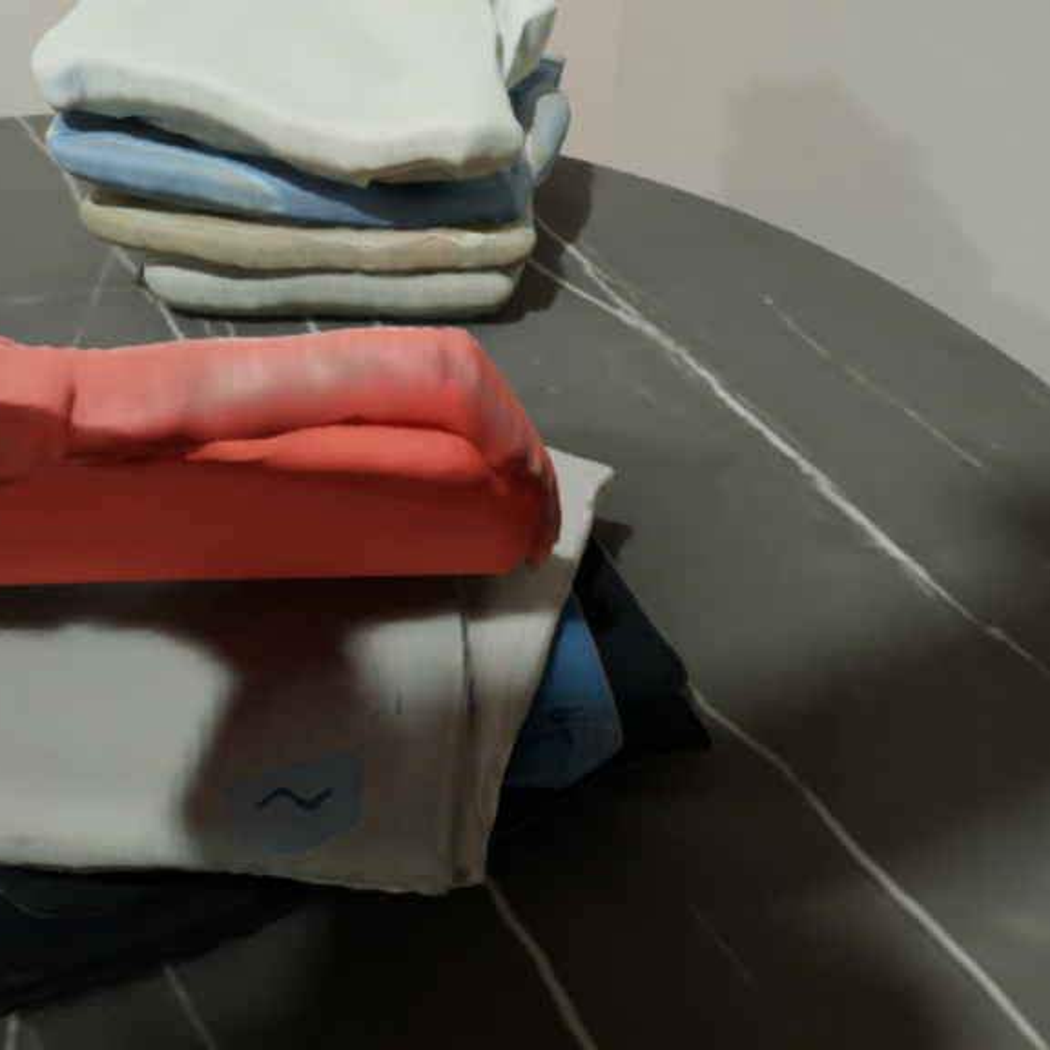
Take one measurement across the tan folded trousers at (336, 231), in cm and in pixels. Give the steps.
Actual span ≈ 27.1 cm
Edges: (87, 228), (535, 234)
Apparent span = √((535 - 87)² + (234 - 228)²) = 448 px
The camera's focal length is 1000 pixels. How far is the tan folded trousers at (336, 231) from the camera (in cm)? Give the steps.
Depth = focal length · actual span / apparent span = 1000 · 27.1 / 448 = 60.5 cm
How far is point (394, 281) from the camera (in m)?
0.61
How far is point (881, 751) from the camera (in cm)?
38.2
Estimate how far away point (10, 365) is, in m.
0.20
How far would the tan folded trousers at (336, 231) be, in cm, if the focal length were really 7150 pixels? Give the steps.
Depth = focal length · actual span / apparent span = 7150 · 27.1 / 448 = 432.5 cm
